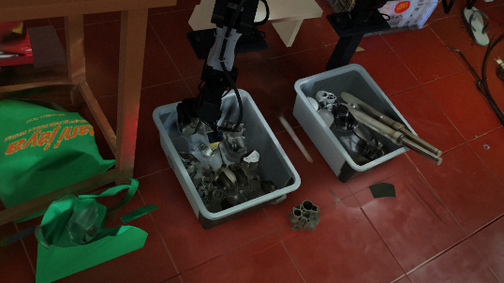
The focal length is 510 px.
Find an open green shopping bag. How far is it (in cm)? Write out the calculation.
Position in the image: (77, 228)
Edge pixels: (71, 194), (98, 264)
Apparent size = sqrt((98 - 71)^2 + (264 - 194)^2) = 75 px
Physical size ≈ 17.9 cm
Distance from the camera = focal length * physical size / apparent size = 510 * 17.9 / 75 = 121.7 cm
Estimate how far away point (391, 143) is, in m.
1.795
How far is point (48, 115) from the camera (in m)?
1.327
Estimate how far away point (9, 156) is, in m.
1.275
